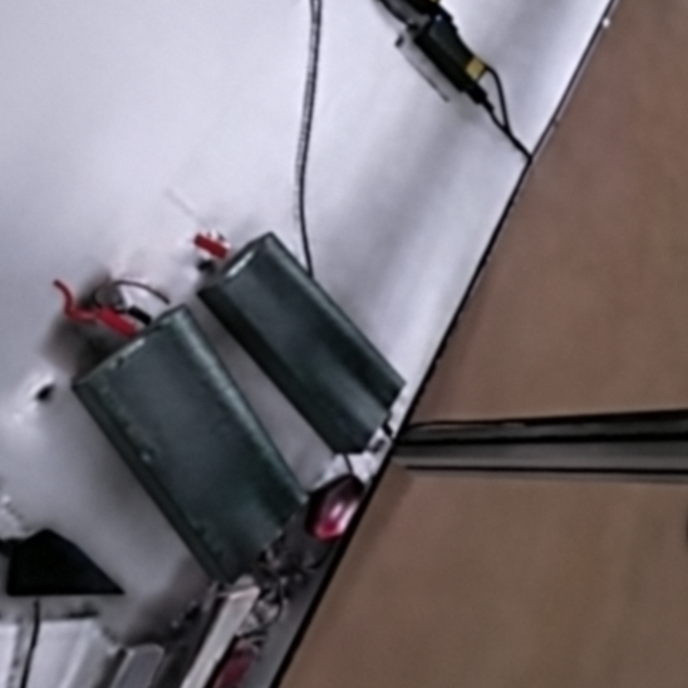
Prompt: What would a ruler say the power supply at (259, 275) is, lengthwise? Answer in centimetres. Tell me briefly.
Response: The physical length of the power supply at (259, 275) comes to roughly 23.6 cm.

Prompt: Planning a pinch grasp on the power supply at (259, 275): how wide is it? Answer in centimetres. Tell me briefly.
Response: The real-world width of the power supply at (259, 275) is close to 10.5 cm.

Prompt: The power supply at (259, 275) is how far from the camera? Answer in centimetres. Tell me briefly.
Response: The distance from the camera to the power supply at (259, 275) is 80.7 cm.

